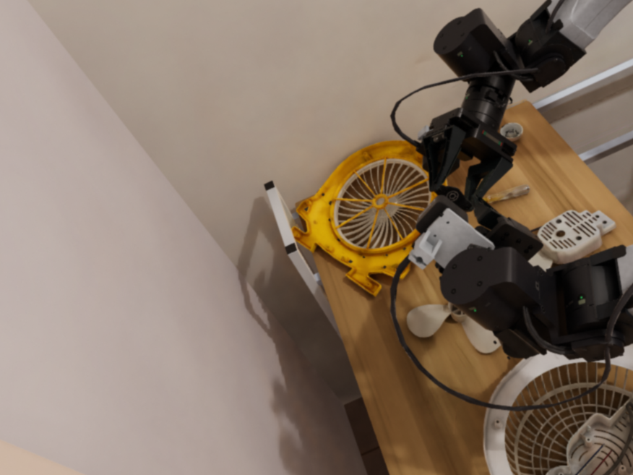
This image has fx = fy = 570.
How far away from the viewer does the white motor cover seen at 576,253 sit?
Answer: 0.813 m
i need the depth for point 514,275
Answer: 0.470 m
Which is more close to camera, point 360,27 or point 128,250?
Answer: Point 128,250
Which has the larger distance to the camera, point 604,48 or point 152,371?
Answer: Point 604,48
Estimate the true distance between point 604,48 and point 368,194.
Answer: 0.516 m
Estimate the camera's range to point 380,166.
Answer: 1.075 m
